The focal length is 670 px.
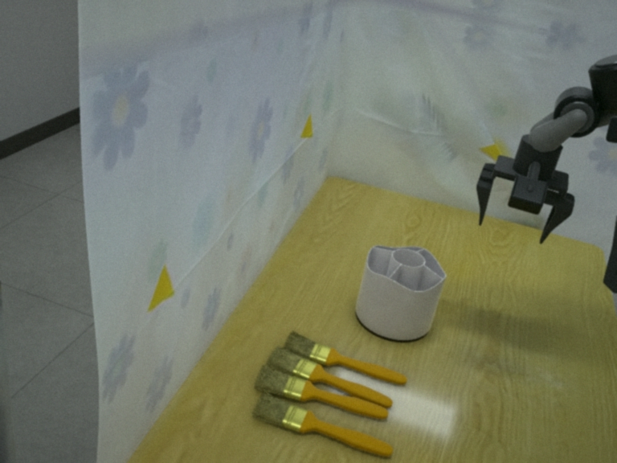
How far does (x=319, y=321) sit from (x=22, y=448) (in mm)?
1016

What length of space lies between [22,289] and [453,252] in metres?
1.502

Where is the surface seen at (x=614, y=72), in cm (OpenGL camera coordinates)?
(37.9, 19.6, -82.3)

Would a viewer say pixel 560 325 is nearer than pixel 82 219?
Yes

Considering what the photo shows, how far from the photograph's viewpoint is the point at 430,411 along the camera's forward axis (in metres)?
0.898

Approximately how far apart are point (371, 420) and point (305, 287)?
0.981 feet

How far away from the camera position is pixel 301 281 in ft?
3.676

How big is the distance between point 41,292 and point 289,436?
1.588m

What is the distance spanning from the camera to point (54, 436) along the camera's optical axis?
1.681 meters

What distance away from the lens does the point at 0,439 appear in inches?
22.08

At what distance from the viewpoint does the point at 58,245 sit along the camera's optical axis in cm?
241.5

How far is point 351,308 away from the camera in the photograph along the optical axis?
1.076 metres

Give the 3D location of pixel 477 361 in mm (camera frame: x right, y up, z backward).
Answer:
(256, -196, -1007)

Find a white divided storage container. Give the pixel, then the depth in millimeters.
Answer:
(414, 286), 1013 millimeters

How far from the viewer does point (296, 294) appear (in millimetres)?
1086

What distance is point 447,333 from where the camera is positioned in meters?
1.057

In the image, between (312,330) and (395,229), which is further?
(395,229)

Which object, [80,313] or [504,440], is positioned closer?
[504,440]
